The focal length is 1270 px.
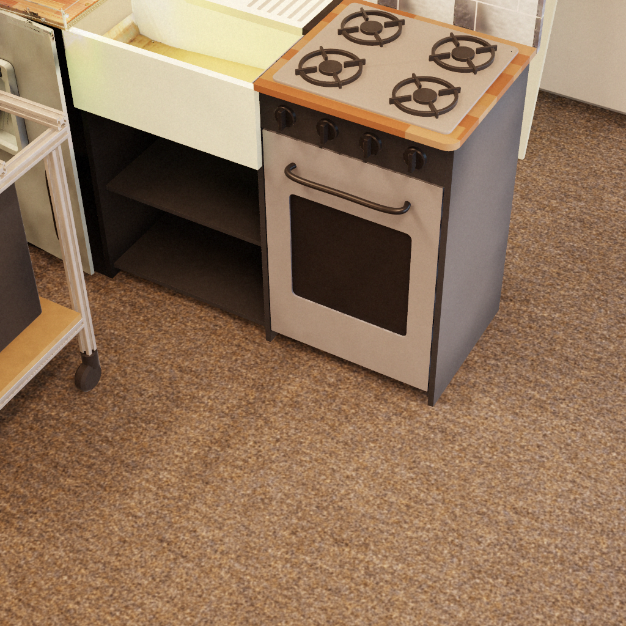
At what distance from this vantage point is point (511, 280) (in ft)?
7.404

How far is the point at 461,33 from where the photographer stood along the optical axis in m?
1.860

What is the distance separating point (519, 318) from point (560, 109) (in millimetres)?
652

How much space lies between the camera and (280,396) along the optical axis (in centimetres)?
205.6

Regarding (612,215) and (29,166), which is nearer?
(29,166)

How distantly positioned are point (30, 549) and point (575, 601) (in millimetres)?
781

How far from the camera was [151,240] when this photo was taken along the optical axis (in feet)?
7.545

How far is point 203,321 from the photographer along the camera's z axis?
218.7 cm

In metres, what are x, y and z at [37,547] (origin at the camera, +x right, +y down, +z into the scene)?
(-0.400, 0.341, 1.843)

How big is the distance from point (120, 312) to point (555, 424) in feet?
2.516

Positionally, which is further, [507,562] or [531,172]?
[531,172]

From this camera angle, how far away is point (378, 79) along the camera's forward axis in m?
1.773

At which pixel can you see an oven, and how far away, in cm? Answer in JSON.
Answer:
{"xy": [367, 290], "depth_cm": 194.9}

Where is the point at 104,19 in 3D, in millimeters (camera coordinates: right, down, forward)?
(-327, -460, 1983)

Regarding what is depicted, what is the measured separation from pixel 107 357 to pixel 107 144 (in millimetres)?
356

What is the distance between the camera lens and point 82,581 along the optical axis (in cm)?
179.9

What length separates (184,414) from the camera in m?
2.030
